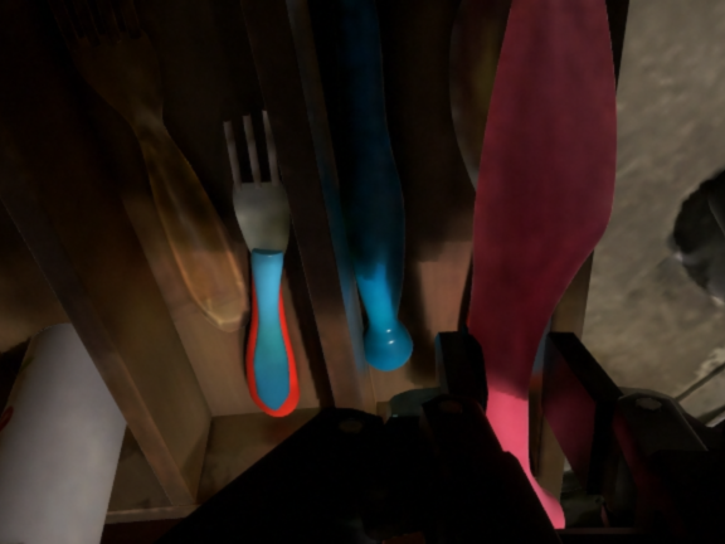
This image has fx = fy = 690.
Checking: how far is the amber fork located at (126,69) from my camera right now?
approx. 0.189 m
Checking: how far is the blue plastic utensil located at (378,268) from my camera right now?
approx. 0.225 m
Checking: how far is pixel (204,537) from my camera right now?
approx. 0.092 m
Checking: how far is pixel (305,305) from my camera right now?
approx. 0.254 m
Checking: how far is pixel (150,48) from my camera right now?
approx. 0.186 m
